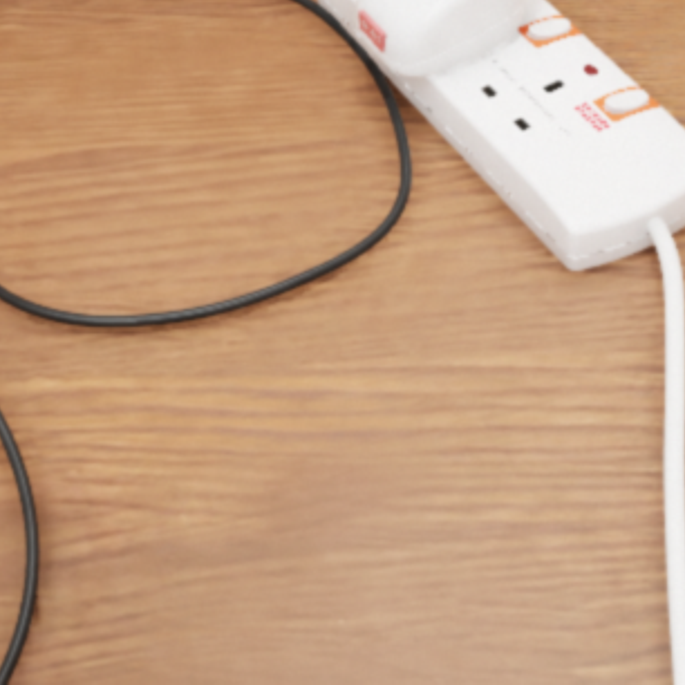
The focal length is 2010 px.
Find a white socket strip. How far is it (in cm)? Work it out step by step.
Pixel: (547, 77)
Edge pixels: (448, 142), (572, 25)
Apparent size = √((572 − 448)² + (142 − 25)²) = 170 px
Actual size ≈ 7.1 cm
Depth = focal length × actual size ÷ apparent size = 2010 × 7.1 ÷ 170 = 83.9 cm
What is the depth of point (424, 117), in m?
0.803
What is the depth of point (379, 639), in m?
0.626
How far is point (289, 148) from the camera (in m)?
0.793
